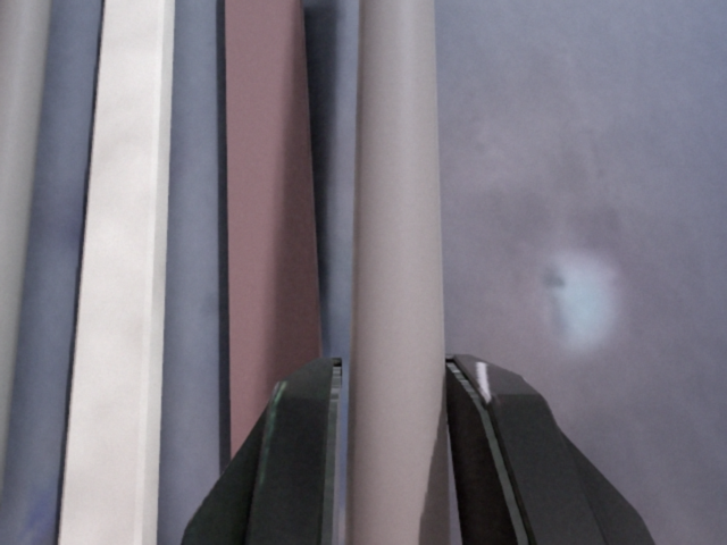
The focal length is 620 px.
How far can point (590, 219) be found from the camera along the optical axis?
170mm

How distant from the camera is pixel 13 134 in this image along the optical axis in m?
0.182

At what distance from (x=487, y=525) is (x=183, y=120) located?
0.161 metres

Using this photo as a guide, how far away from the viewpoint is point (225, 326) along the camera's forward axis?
17.0 centimetres

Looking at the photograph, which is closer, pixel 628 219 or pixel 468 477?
pixel 468 477

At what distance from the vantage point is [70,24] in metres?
0.213

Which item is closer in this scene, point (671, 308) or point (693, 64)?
point (671, 308)

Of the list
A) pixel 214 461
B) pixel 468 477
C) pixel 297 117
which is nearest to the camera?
pixel 468 477

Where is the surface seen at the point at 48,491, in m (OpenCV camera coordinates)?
(-0.080, 0.056, 0.159)

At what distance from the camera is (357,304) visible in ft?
0.341

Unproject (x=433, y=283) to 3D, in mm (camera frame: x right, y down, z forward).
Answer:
(12, 2, 104)

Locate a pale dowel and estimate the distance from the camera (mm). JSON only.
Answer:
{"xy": [390, 487], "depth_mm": 90}

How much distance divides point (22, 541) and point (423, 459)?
0.120 metres

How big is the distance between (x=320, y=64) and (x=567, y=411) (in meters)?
0.127

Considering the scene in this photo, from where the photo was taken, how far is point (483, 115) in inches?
7.29

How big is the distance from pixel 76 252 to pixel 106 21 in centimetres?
7.5

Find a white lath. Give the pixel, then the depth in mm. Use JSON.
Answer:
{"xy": [130, 139], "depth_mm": 180}

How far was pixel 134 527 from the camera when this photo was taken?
143mm

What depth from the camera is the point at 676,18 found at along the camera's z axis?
0.625 ft
